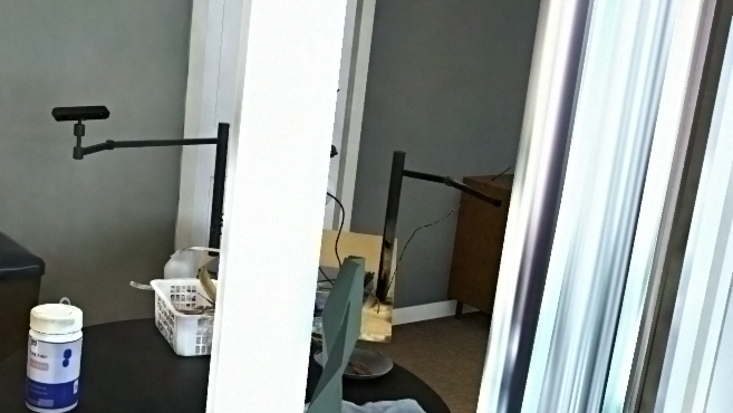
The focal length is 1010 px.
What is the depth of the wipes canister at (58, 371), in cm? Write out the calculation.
Actual span ≈ 10.8 cm
Edges: (27, 370), (79, 373)
Span in the image = √((79 − 27)² + (373 − 370)²) = 52 px
Distance from the camera = focal length × actual span ÷ span in the image = 1010 × 10.8 ÷ 52 = 209.8 cm
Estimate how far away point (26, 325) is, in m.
3.50
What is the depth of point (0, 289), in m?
3.39
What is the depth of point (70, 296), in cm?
409.6
